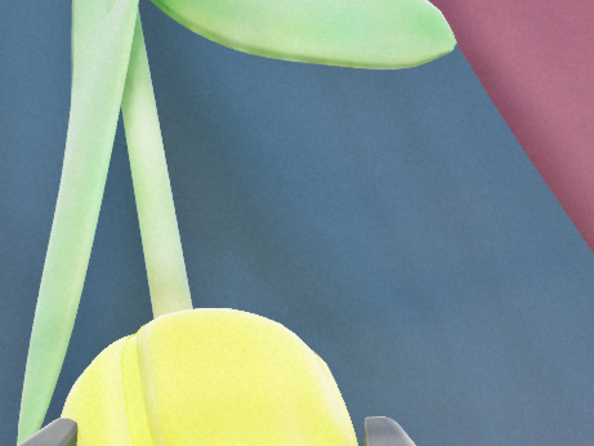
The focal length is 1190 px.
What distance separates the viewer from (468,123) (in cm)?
18.8

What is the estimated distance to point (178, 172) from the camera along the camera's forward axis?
186 mm

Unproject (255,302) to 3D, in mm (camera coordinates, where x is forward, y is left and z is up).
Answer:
(170, 6, -11)

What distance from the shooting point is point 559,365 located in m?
0.159

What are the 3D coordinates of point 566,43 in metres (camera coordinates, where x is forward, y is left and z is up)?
(0.206, -0.046, 0.031)

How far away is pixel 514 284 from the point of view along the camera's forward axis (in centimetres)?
16.8

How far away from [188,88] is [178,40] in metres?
0.011

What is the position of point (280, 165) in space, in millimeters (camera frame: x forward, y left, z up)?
(186, 3, 9)

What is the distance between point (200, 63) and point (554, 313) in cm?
7.4

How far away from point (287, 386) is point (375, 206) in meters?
0.068

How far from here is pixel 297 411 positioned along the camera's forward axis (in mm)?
113

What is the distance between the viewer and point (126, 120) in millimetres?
159

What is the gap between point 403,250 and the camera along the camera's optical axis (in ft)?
0.569

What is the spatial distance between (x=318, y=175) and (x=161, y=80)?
34 mm

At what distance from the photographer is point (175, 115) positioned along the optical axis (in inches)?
7.62

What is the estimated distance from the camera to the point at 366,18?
0.142 metres
